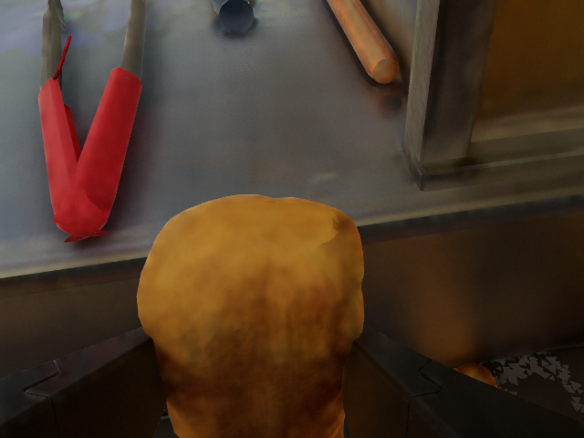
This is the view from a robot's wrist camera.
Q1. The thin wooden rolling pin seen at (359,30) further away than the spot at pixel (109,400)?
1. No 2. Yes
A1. 2

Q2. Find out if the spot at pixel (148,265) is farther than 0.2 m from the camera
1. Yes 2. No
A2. 2

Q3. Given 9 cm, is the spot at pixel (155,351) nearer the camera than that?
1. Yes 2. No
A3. 2

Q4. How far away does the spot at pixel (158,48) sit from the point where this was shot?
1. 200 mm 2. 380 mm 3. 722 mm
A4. 2

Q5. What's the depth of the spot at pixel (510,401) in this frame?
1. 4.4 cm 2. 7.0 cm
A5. 2

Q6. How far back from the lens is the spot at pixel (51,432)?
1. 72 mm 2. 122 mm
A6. 1

